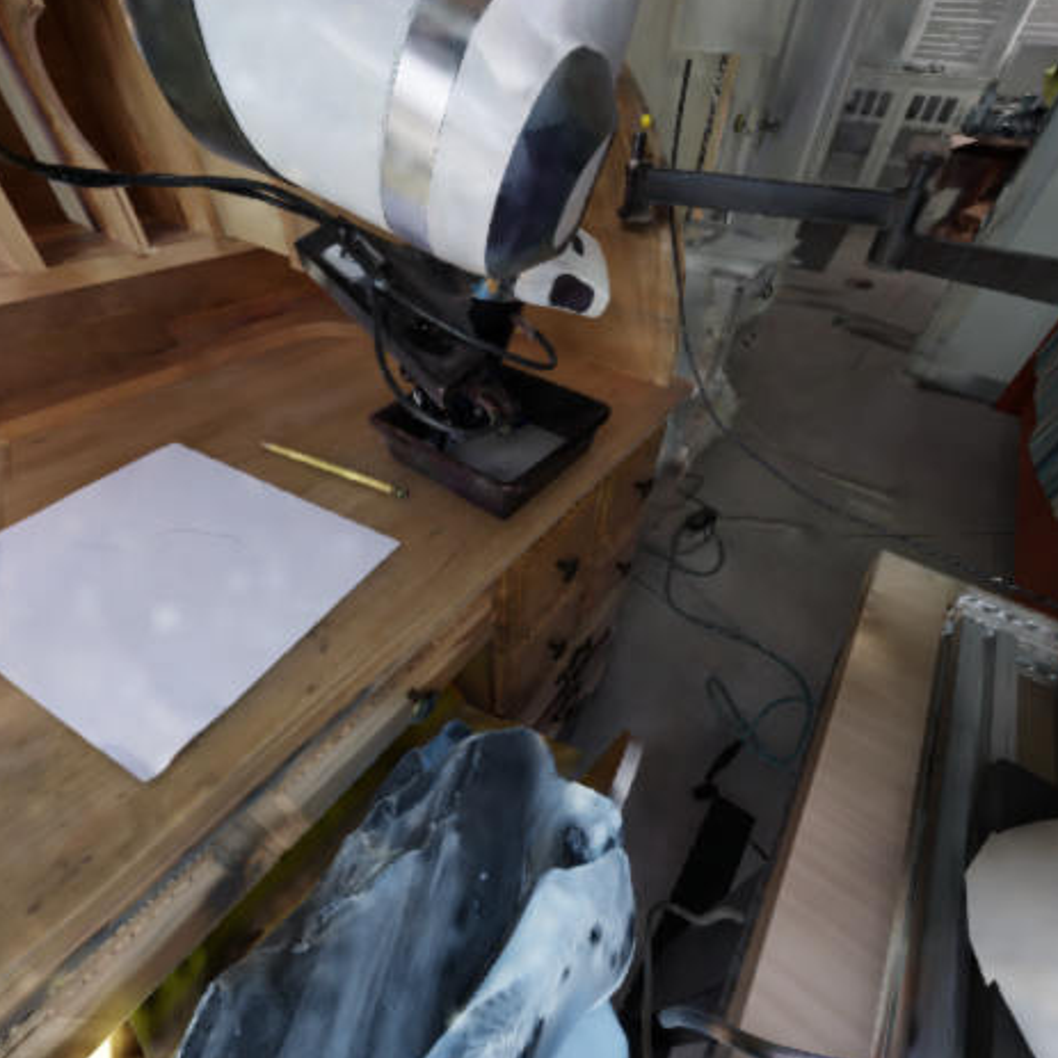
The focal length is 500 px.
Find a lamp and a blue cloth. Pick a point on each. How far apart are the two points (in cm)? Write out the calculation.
Lamp: at (718, 17), depth: about 109.4 cm
Blue cloth: at (398, 1040), depth: about 23.1 cm
Offset in the image plane: about 143.4 cm
Depth offset = 109.4 - 23.1 = 86.3 cm
Straight-line distance = sqrt(offset in the image plane^2 + depth offset^2) = sqrt(143.4^2 + 86.3^2) = 167.4 cm
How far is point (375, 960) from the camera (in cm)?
23.6
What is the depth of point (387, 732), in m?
0.407
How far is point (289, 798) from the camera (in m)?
0.334
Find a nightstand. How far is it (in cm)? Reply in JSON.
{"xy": [757, 295], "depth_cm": 146.0}
